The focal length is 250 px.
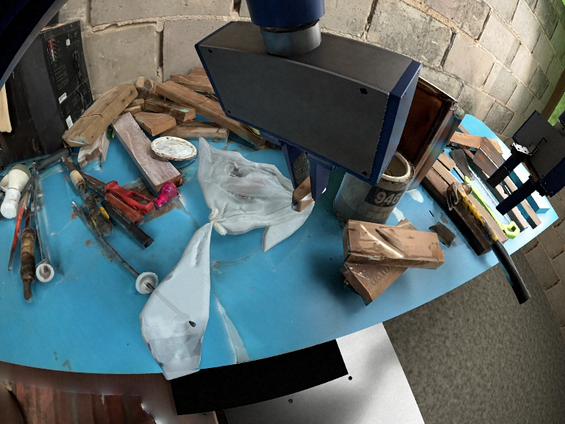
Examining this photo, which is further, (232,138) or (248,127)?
(232,138)

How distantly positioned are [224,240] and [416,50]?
0.936 metres

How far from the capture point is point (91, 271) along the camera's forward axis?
278 millimetres

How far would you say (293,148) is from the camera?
239 mm

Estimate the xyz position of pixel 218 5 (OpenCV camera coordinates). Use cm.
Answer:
(-16.9, -54.1, 49.5)

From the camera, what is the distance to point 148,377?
12.16 inches

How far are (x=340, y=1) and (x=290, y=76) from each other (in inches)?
27.56

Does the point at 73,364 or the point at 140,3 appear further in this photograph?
the point at 140,3

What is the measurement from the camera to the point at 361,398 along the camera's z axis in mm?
541

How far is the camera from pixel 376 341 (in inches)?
25.87

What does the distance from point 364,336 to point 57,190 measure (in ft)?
2.817

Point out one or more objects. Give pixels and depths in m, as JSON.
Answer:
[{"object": "small block", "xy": [298, 196], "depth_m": 0.278}, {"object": "wooden block", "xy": [371, 242], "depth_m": 0.319}, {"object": "pale plank", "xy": [154, 175], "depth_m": 0.398}, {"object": "whitish-brown block", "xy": [89, 157], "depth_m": 0.408}, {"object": "long brown plank", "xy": [190, 98], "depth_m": 0.511}, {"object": "white plastic bag", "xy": [181, 297], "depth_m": 0.262}]

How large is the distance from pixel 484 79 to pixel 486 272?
126.4cm

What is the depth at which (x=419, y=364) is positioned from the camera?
3.063 feet

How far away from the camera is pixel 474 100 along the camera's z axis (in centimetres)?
96.1

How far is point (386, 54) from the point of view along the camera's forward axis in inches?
4.65

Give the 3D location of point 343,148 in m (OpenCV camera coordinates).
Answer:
(0.040, -0.042, 0.162)

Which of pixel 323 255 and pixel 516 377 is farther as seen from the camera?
pixel 516 377
